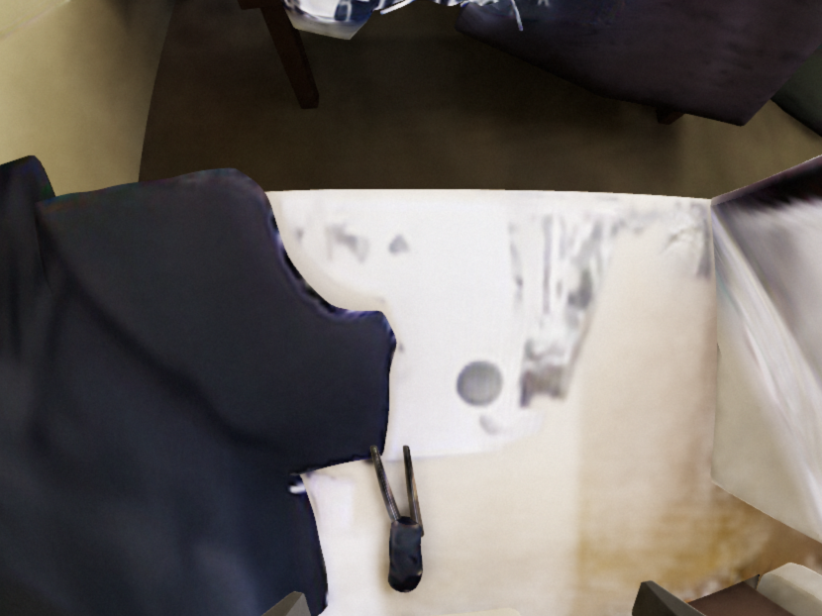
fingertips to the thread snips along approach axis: 79 mm.
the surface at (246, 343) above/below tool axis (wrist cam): 44 mm up.
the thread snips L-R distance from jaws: 31 mm left.
